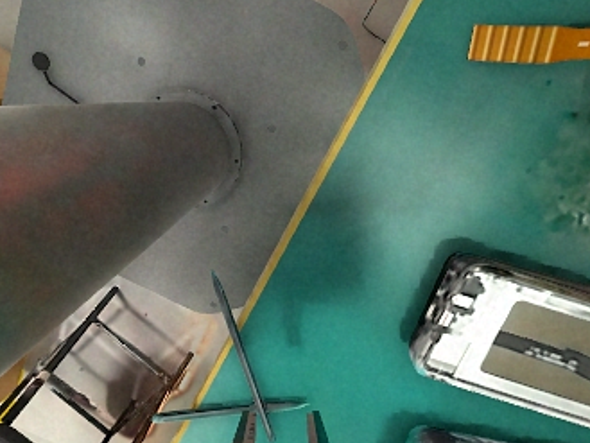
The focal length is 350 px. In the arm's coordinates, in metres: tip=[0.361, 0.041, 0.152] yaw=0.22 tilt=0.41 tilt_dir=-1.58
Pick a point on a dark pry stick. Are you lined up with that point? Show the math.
Dark pry stick: pixel (268, 425)
Where the gripper would land: (288, 356)
Gap right in the picture ≈ -0.014 m
Gap up in the picture ≈ -0.053 m
Picture right, in the arm's axes = (cos(yaw), sin(yaw)) = (cos(0.22), sin(0.22)) = (0.976, 0.218)
Picture up, in the arm's axes = (-sin(yaw), cos(yaw)) = (-0.218, 0.976)
Move = gap right × picture right + gap up × picture up = -0.014 × (0.976, 0.218) + (-0.053) × (-0.218, 0.976) = (-0.002, -0.055) m
Target = tip + move = (0.361, 0.041) + (-0.002, -0.055) = (0.359, -0.014) m
Distance to move = √((-0.002)² + (-0.055)²) = 0.055 m
Lined up (within 0.02 m)? 0.055 ≥ 0.02, so no
